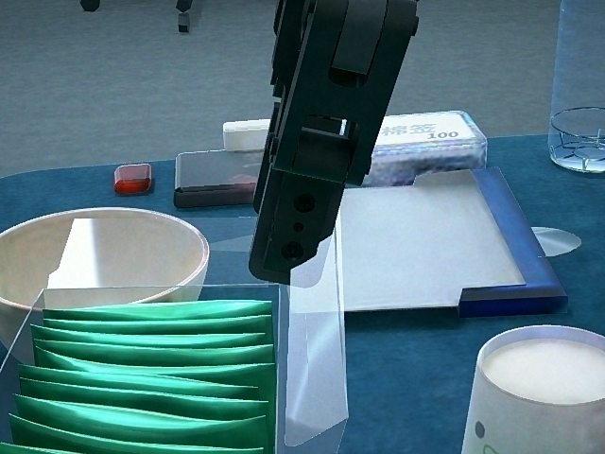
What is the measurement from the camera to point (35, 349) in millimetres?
545

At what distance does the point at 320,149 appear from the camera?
35.9cm

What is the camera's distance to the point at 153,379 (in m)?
0.51

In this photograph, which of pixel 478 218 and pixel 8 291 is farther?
pixel 478 218

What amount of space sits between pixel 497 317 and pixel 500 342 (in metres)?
0.25

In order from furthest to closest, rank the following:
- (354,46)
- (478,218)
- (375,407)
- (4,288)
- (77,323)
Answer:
1. (478,218)
2. (4,288)
3. (375,407)
4. (77,323)
5. (354,46)

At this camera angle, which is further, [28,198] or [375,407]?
[28,198]

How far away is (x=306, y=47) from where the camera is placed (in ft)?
1.09

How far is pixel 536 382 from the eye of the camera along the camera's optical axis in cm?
44.8

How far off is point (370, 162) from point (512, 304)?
0.37 metres

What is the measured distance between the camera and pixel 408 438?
61.8cm

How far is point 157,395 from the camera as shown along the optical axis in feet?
1.63

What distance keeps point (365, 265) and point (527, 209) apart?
142 mm

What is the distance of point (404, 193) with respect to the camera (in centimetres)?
83.6

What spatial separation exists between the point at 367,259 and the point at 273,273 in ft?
1.17

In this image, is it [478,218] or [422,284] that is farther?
[478,218]

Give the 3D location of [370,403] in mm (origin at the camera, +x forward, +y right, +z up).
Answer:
(645, 32, -84)

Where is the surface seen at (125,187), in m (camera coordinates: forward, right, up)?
(0.870, -0.114, 0.025)

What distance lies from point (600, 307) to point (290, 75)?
0.40 metres

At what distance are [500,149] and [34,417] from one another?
509 mm

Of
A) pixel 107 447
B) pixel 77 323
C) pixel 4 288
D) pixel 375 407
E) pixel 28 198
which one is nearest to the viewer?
pixel 107 447

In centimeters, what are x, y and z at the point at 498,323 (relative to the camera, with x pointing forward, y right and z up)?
(71.1, 10.3, -5.1)

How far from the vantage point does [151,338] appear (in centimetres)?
53.4
